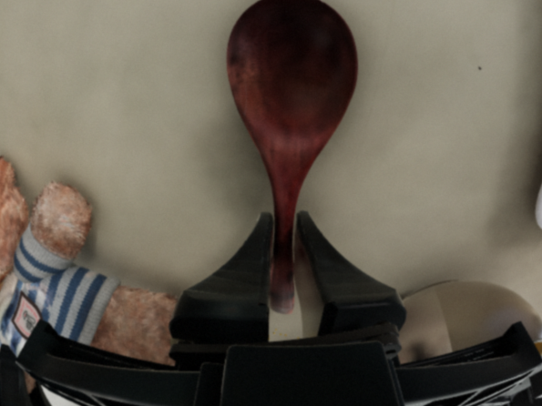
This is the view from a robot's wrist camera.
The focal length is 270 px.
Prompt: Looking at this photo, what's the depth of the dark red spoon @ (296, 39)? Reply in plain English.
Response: Maybe 72 mm.

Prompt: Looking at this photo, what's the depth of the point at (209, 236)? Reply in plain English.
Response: Maybe 156 mm.

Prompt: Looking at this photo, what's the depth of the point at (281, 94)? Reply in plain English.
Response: Maybe 89 mm.

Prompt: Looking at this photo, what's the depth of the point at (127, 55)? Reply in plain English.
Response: Maybe 97 mm.

